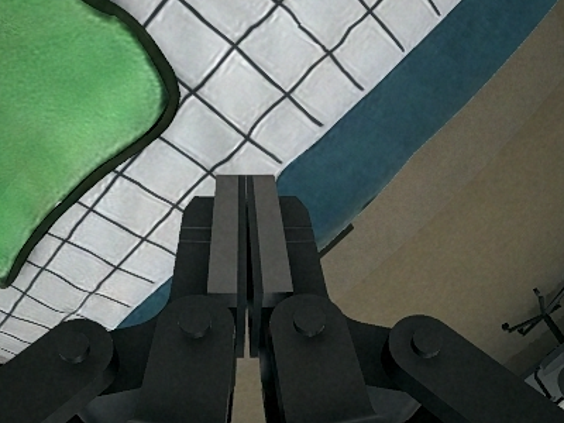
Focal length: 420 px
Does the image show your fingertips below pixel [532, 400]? No.
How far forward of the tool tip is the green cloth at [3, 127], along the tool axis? 12.3 centimeters.
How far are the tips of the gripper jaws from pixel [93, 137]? About 18.1 centimeters.
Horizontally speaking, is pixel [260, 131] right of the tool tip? Yes
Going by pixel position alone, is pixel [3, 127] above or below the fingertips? Pixel [3, 127] appears above the fingertips in the photo.
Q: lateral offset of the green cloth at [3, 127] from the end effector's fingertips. 13.9 centimeters to the left or so.
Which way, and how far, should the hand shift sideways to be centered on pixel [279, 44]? Something like 2.5 centimeters to the right.
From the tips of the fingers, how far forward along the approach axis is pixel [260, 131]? Close to 16.5 centimeters.
